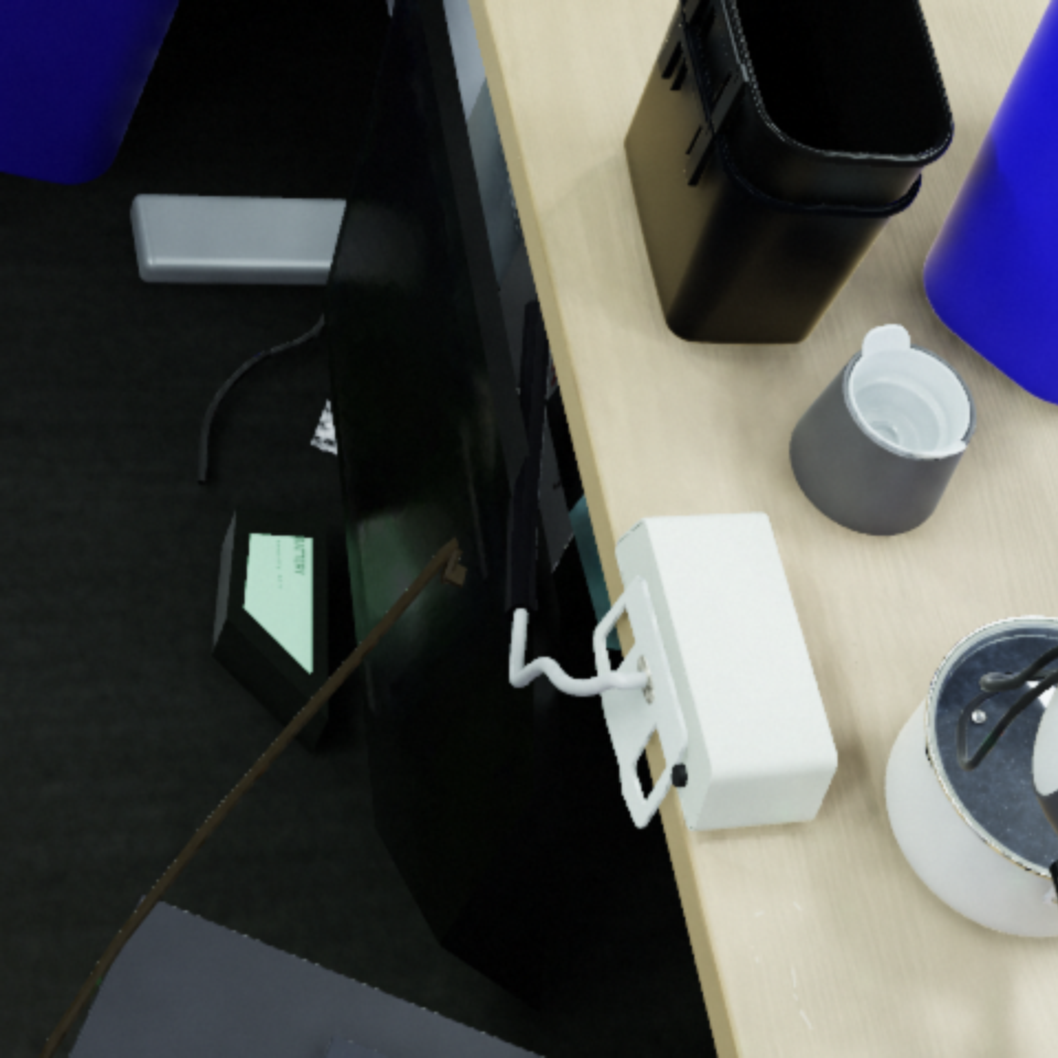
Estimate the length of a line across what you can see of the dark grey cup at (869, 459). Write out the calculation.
Real size ≈ 10.0 cm
Edges: (811, 403), (929, 517)
Size in the image = √((929 − 811)² + (517 − 403)²) = 164 px
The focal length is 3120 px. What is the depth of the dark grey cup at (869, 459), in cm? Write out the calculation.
Distance = focal length × real size / size in the image = 3120 × 10.0 / 164 = 190.2 cm
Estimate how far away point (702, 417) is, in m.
1.884
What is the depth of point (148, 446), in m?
2.600
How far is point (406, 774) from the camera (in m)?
2.354
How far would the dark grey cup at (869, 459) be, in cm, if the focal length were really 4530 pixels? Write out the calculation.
Distance = focal length × real size / size in the image = 4530 × 10.0 / 164 = 276.2 cm
